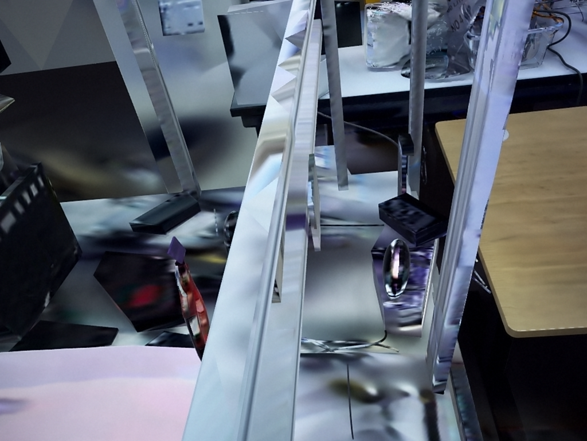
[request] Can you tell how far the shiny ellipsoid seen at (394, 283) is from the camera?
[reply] 991 millimeters.
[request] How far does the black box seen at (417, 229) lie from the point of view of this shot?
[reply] 1094 millimeters.
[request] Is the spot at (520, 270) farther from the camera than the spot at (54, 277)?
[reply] No.
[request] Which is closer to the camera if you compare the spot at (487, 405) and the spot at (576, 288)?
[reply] The spot at (576, 288).
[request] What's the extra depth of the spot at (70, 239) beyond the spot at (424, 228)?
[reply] 284 millimeters.
